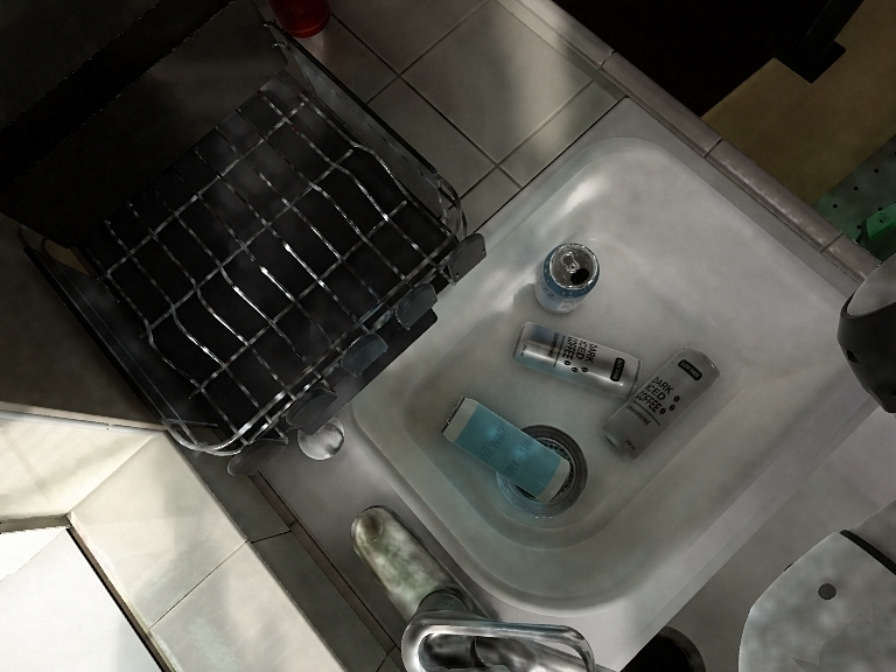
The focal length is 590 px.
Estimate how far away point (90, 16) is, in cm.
60.9
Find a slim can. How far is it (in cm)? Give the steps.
Location: (688, 372)
Edge pixels: (613, 447), (708, 356)
Size in pixels = sqrt((708 - 613)^2 + (447 - 356)^2) = 132 px
Actual size: about 16.0 cm
Distance from the camera = focal length * actual size / size in pixels = 590 * 16.0 / 132 = 71.5 cm
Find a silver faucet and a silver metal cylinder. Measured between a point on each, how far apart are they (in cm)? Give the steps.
Silver faucet: pixel (407, 590), depth: about 53.5 cm
Silver metal cylinder: pixel (544, 355), depth: about 72.9 cm
Difference in the image plane: about 26.1 cm
Depth difference = 72.9 - 53.5 = 19.4 cm
Distance = sqrt(difference in the image plane^2 + depth difference^2) = sqrt(26.1^2 + 19.4^2) = 32.5 cm
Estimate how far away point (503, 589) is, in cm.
54.0
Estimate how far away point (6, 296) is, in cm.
45.0
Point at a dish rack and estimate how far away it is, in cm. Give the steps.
Location: (141, 355)
Edge pixels: (115, 368), (396, 132)
Size in pixels = sqrt((396 - 115)^2 + (368 - 132)^2) = 367 px
Actual size: about 32.6 cm
Distance from the camera = focal length * actual size / size in pixels = 590 * 32.6 / 367 = 52.4 cm
